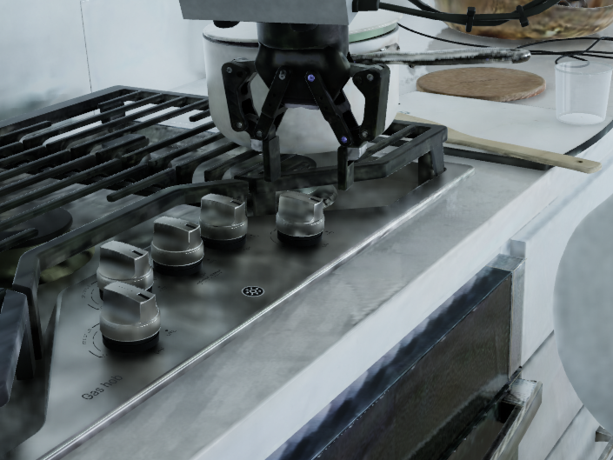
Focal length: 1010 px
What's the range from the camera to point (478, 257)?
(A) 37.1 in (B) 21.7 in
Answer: (A) 37.1 in
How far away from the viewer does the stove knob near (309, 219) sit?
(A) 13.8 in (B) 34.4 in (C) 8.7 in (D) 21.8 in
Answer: (B) 34.4 in
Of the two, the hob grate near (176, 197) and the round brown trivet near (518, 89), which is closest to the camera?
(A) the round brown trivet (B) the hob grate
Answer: (B) the hob grate
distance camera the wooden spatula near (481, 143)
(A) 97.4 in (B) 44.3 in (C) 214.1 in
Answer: (B) 44.3 in
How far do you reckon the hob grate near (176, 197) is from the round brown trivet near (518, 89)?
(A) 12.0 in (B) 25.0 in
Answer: (B) 25.0 in
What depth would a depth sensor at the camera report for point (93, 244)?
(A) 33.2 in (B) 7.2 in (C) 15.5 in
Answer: (A) 33.2 in
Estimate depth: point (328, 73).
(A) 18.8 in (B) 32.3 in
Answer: (B) 32.3 in
